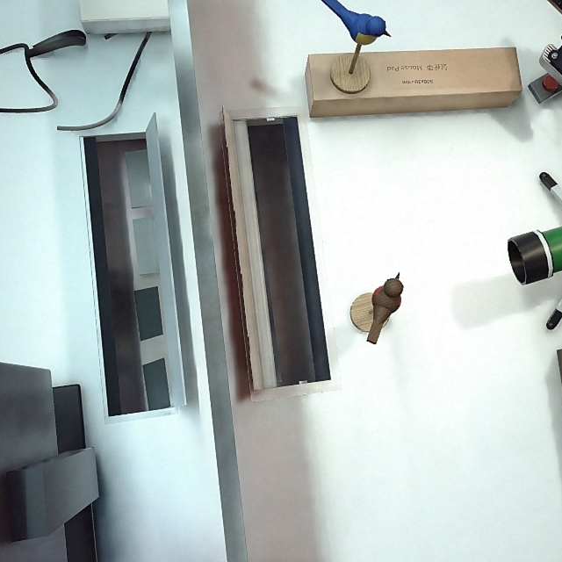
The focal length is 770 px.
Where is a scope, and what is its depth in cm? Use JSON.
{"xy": [539, 262], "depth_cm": 91.5}
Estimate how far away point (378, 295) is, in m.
0.908
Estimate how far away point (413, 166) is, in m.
1.094
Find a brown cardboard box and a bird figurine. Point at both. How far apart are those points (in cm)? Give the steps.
Brown cardboard box: at (453, 73), depth ≈ 105.8 cm
Bird figurine: at (363, 315), depth ≈ 103.4 cm
Offset across the image ≈ 35.6 cm
Depth offset = 105.8 − 103.4 = 2.4 cm
Straight-line distance = √(offset across the image² + depth offset²) = √(35.6² + 2.4²) = 35.7 cm
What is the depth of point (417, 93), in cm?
104.3
